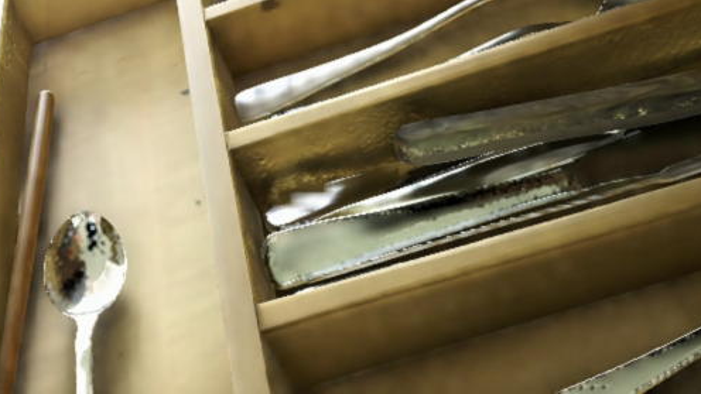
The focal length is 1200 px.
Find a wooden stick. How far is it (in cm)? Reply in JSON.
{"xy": [27, 237], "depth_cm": 47.0}
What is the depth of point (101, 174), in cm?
50.5
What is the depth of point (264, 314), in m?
0.362
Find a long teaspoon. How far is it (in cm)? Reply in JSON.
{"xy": [92, 288], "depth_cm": 44.2}
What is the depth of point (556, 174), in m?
0.405
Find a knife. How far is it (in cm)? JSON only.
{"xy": [416, 146], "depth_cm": 41.9}
